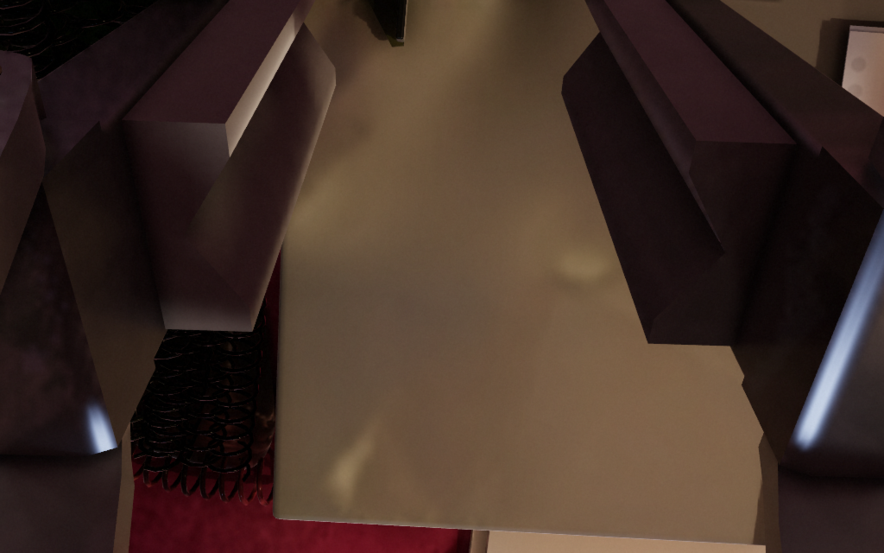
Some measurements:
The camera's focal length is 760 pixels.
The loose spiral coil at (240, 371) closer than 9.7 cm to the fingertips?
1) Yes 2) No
2

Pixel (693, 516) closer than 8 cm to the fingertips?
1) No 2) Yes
1

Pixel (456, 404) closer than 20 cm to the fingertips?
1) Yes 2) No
1

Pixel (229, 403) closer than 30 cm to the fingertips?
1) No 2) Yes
2

